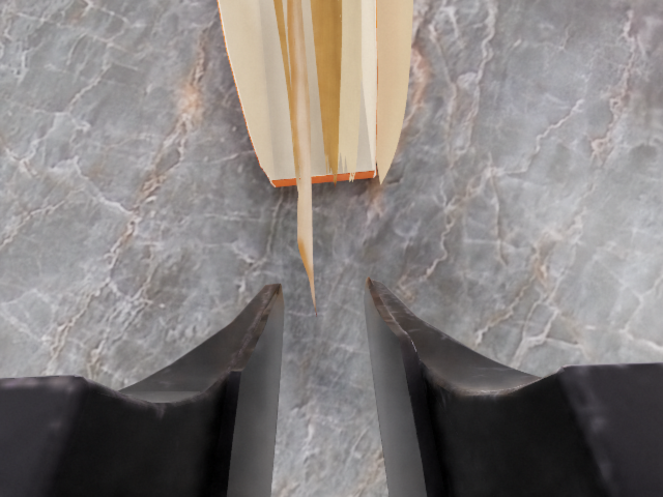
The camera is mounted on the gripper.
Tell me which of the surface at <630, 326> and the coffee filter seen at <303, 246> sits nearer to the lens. The coffee filter seen at <303, 246>.
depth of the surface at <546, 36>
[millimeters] 234 millimeters.
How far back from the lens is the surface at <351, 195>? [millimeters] 224 millimeters.
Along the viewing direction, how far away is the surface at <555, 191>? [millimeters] 225 millimeters.
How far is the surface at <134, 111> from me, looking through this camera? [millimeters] 228 millimeters.
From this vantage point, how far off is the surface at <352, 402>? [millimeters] 213 millimeters.
